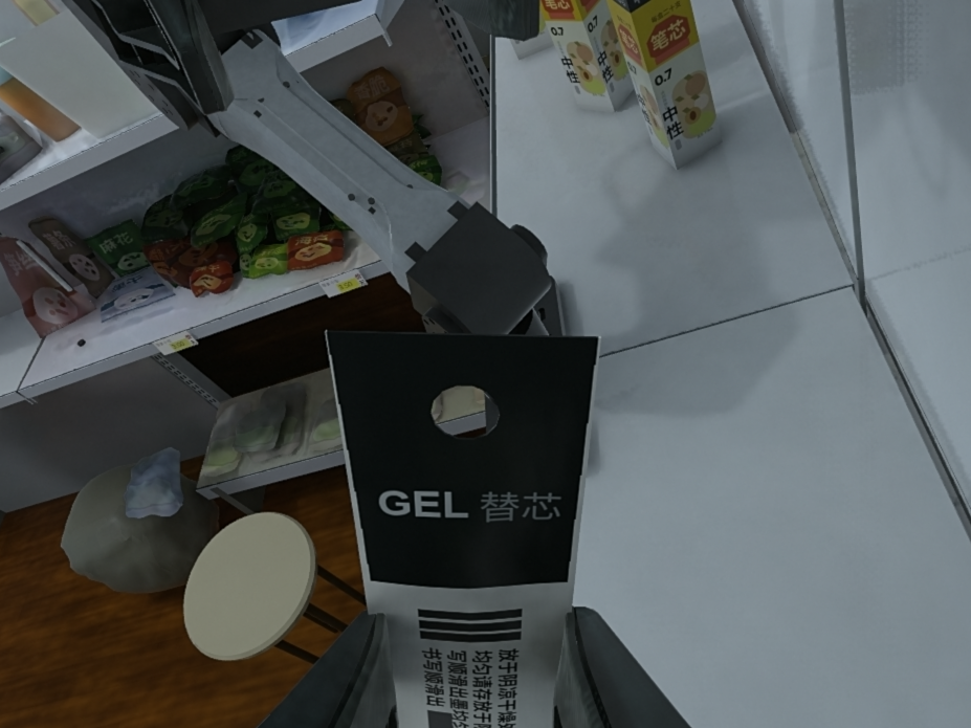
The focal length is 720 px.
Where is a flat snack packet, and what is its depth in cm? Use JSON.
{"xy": [137, 296], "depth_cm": 165.6}
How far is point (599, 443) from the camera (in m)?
0.513
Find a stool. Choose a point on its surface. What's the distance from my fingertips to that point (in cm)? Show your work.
Where the fingertips would meet: pixel (472, 650), depth ≈ 9.6 cm
Stool: pixel (240, 621), depth ≈ 137.2 cm
Ahead = object depth - fingertip depth = 137.2 - 9.6 = 127.6 cm
Right of the fingertips ≈ -52.2 cm
Down from the fingertips ≈ 38.5 cm
Straight-line distance = √(ahead² + right² + down²) = √(127.6² + (-52.2)² + 38.5²) = 143.1 cm
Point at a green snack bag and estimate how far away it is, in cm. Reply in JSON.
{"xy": [211, 229], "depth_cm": 152.8}
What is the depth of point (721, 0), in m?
0.755
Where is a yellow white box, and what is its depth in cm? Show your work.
Location: (668, 91)
Edge pixels: (634, 87), (704, 65)
Size in pixels = √((704 - 634)² + (87 - 65)²) = 73 px
Physical size ≈ 6.2 cm
Depth = focal length × physical size / size in pixels = 720 × 6.2 / 73 = 61.2 cm
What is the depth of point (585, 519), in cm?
48.2
